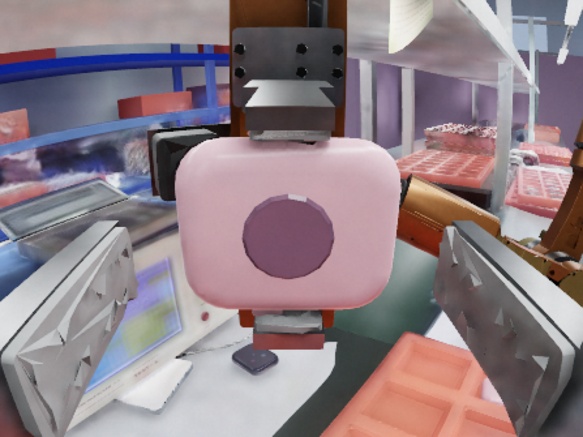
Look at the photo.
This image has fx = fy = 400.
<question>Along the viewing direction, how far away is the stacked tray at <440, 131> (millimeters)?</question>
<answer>1703</answer>
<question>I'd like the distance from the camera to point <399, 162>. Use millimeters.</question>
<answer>1375</answer>
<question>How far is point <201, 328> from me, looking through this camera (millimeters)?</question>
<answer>425</answer>
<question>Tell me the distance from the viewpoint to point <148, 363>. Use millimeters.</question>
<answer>361</answer>
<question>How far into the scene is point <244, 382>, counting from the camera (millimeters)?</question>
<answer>380</answer>
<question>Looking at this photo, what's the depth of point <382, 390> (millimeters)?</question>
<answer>334</answer>
